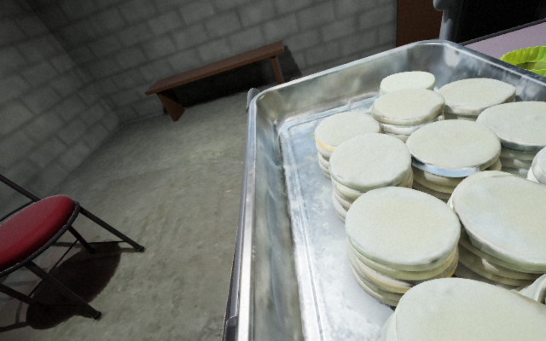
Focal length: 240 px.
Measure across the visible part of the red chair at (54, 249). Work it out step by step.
Physical size ≈ 54.2 cm
Edges: (28, 304), (77, 201)
Apparent size = √((77 - 28)² + (304 - 201)²) = 114 px
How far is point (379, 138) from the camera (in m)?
0.242
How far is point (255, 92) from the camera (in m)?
0.554
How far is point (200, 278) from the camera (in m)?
1.142
